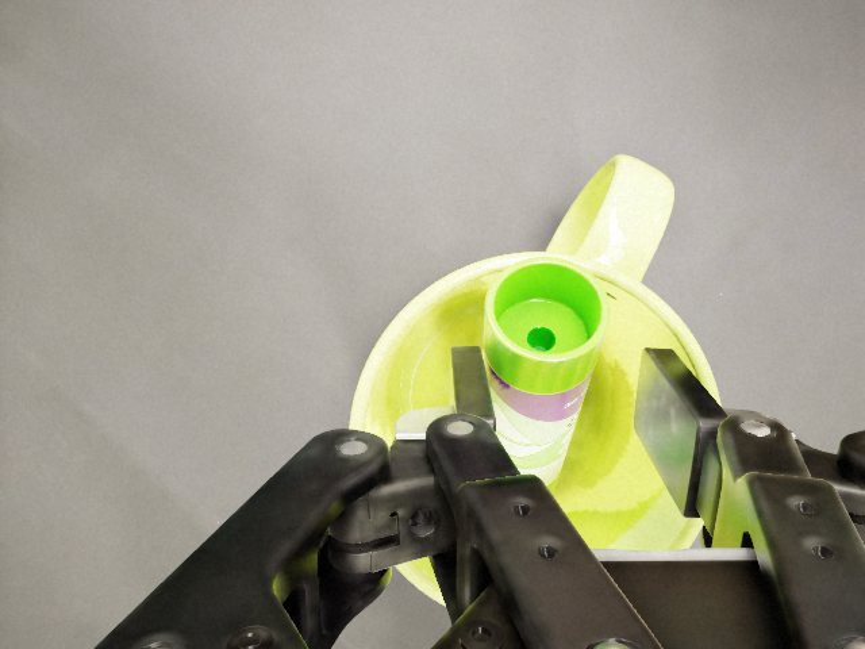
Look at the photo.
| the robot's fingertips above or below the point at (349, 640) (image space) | above |
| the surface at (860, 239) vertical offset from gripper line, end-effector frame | up by 1.0cm |
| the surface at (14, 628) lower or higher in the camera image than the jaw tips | lower |
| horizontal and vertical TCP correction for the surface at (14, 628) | left by 17.8cm; down by 11.8cm |
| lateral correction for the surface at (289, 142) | left by 7.9cm |
